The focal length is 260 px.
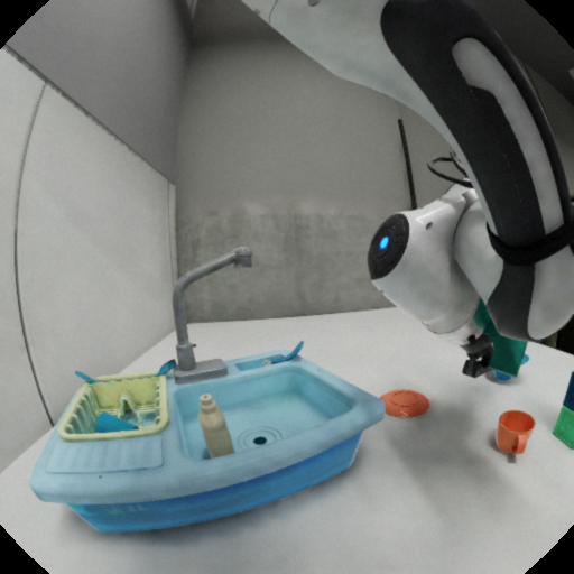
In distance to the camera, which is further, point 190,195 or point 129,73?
point 190,195

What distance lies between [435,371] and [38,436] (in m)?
0.82

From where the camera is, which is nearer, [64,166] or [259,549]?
[259,549]

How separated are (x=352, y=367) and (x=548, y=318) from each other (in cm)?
51.4

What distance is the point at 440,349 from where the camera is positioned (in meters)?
0.62

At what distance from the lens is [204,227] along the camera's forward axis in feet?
3.79

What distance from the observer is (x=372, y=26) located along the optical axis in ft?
0.24

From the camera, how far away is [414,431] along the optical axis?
31.6cm

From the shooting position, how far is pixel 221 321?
120.1cm

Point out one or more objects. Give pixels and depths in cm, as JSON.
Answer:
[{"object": "beige bottle", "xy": [213, 429], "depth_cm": 22.0}, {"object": "grey toy faucet", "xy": [188, 364], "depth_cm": 35.3}, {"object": "orange cup", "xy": [514, 438], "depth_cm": 19.3}, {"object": "orange plate", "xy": [405, 407], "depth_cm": 37.2}, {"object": "yellow dish rack", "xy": [139, 400], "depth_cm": 32.7}, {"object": "blue toy sink", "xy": [325, 419], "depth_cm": 32.5}]

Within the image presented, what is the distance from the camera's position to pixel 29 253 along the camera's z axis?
0.958ft

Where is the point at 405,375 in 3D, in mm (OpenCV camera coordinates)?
(265, 197, 510)

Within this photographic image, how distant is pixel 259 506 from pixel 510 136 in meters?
0.37

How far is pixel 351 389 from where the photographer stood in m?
0.30

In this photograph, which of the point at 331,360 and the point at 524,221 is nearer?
the point at 524,221

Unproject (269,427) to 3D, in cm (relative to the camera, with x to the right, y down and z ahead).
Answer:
(-2.4, 19.7, 32.3)

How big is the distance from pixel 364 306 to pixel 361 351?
590 mm

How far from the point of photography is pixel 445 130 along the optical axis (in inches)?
3.74
